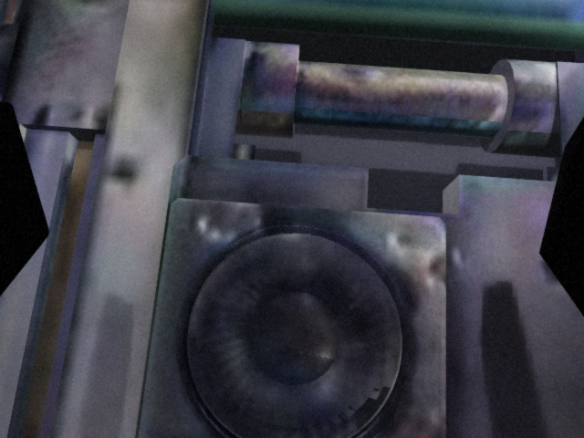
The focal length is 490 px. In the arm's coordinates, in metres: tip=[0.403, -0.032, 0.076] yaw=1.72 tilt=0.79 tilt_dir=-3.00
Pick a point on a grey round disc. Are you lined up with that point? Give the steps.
Grey round disc: at (253, 325)
Spot straight below the gripper: (292, 228)
Error right in the picture ≈ -0.008 m
Error up in the picture ≈ -0.021 m
Picture right, in the arm's axes = (cos(yaw), sin(yaw)) = (cos(1.72), sin(1.72)) = (-0.149, 0.989)
Picture up, in the arm's axes = (-sin(yaw), cos(yaw)) = (-0.989, -0.149)
Move = error right · picture right + error up · picture up = -0.008 · (-0.149, 0.989) + (-0.021) · (-0.989, -0.149) = (0.022, -0.005) m
Goal = tip + move = (0.403, -0.032) + (0.022, -0.005) = (0.425, -0.037) m
Distance to move = √(0.022² + (-0.005)²) = 0.023 m
Lined up (within 0.02 m)? 0.023 ≥ 0.02, so no
